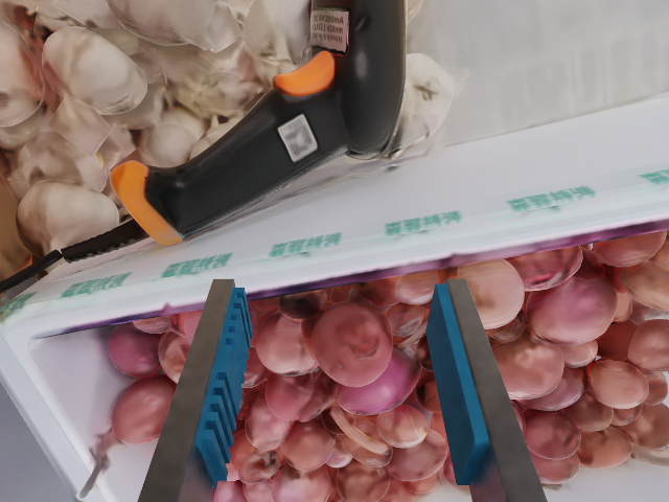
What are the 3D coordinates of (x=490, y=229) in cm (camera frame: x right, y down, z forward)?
(6.3, -0.9, 17.9)

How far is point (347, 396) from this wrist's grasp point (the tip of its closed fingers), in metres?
0.139

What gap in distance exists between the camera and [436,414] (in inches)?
14.34

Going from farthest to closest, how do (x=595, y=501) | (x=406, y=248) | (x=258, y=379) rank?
(x=595, y=501) > (x=258, y=379) > (x=406, y=248)

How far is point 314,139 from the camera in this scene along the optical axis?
225mm

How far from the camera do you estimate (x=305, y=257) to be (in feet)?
0.623

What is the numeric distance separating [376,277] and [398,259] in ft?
0.039

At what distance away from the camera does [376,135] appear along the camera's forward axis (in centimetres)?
23.1

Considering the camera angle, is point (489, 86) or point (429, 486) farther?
point (429, 486)

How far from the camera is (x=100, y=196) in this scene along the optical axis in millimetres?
265

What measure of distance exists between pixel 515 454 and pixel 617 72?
0.280 m

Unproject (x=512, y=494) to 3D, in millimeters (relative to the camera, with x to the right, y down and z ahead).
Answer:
(33, 45, 81)

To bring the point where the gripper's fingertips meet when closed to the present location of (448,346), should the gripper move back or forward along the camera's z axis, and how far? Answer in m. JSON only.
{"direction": "back", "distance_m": 0.022}

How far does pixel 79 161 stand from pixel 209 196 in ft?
0.338

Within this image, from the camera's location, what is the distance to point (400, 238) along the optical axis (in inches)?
7.21

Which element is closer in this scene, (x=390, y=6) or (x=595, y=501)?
(x=390, y=6)

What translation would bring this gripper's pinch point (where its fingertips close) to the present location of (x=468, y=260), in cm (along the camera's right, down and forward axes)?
(5.2, -1.3, 4.5)

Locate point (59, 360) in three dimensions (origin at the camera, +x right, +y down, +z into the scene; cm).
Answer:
(-14.3, 5.7, 23.0)

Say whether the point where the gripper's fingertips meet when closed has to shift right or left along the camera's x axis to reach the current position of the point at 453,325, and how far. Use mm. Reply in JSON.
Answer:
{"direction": "right", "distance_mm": 29}

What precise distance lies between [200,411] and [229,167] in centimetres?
14.3

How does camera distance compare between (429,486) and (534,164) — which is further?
(429,486)

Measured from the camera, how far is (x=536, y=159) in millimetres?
227

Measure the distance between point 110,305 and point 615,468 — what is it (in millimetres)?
388

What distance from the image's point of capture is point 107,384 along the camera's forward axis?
0.258 metres

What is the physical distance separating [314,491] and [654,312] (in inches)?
11.22

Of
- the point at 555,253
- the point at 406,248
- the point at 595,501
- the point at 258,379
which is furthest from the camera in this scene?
the point at 595,501

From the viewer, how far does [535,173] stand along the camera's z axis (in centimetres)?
20.8
